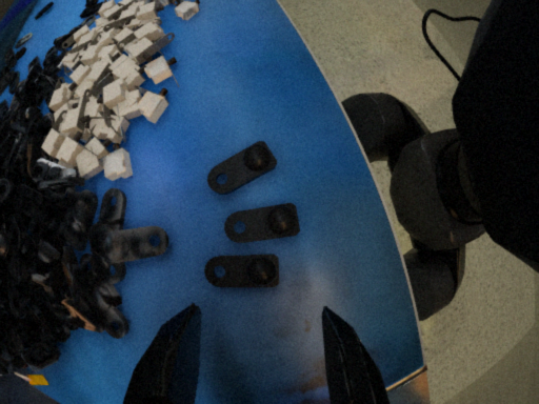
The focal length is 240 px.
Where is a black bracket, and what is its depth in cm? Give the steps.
Location: (252, 265)
Edges: (204, 270), (278, 270)
Apparent size = 278 - 204 = 74 px
Physical size ≈ 4.4 cm
Distance from the camera = focal length * physical size / apparent size = 240 * 4.4 / 74 = 14.3 cm
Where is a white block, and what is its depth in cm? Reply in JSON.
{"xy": [119, 162], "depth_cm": 14.0}
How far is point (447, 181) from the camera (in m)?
0.192
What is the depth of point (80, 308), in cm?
12.0
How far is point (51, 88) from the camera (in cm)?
15.7
